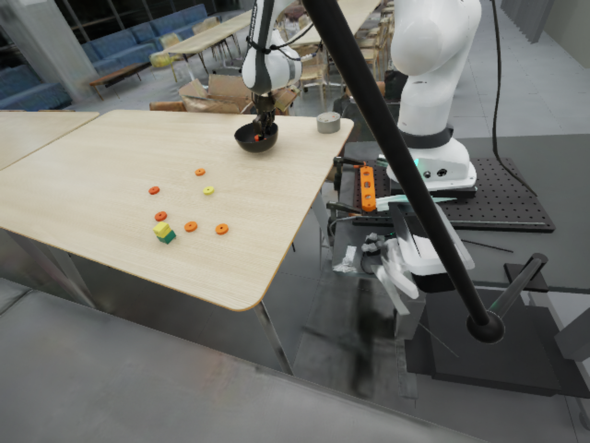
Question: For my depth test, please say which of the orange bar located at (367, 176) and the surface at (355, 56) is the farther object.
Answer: orange bar located at (367, 176)

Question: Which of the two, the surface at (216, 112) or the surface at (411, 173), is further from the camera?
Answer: surface at (216, 112)

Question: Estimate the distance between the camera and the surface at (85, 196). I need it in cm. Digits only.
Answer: 100.3

